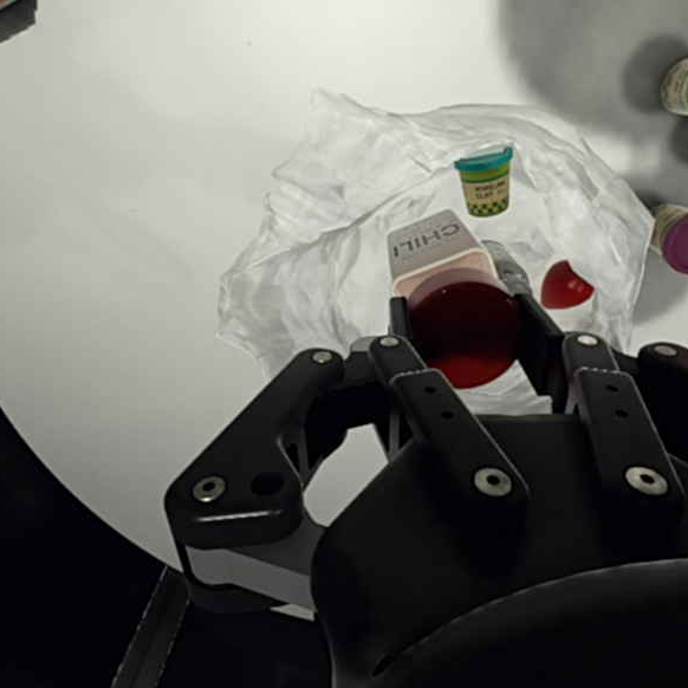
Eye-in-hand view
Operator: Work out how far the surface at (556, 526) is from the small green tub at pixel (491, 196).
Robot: About 306 millimetres apart.
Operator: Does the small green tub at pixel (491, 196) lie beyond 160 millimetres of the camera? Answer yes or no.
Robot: Yes
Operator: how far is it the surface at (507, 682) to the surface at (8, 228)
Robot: Approximately 511 millimetres.
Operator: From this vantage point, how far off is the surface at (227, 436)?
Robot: It's roughly 93 millimetres from the lens.
